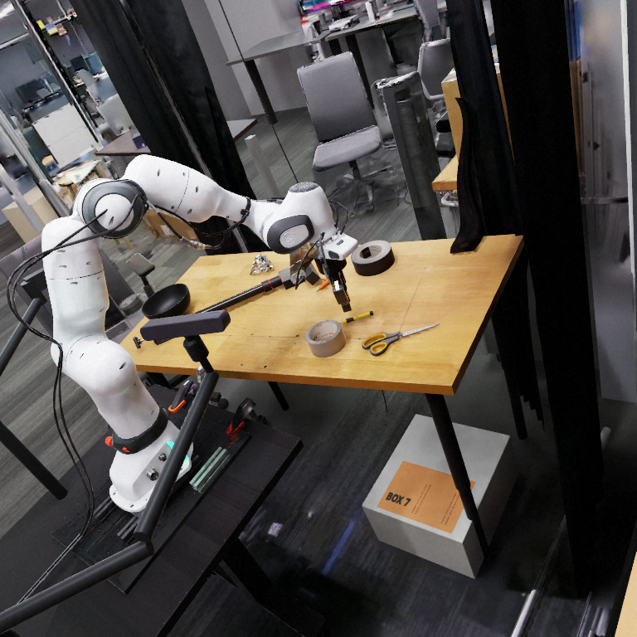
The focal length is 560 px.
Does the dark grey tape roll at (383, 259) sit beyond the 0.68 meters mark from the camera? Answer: yes
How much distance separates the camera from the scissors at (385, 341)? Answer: 1.40 meters
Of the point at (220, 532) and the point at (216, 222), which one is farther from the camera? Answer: the point at (216, 222)
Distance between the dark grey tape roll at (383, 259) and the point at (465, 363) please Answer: 0.48 meters
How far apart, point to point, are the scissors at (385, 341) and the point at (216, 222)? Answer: 1.15 meters
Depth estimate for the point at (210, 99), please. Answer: 1.90 meters
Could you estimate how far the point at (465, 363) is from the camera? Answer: 1.29 meters
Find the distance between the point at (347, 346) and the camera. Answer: 1.46 meters
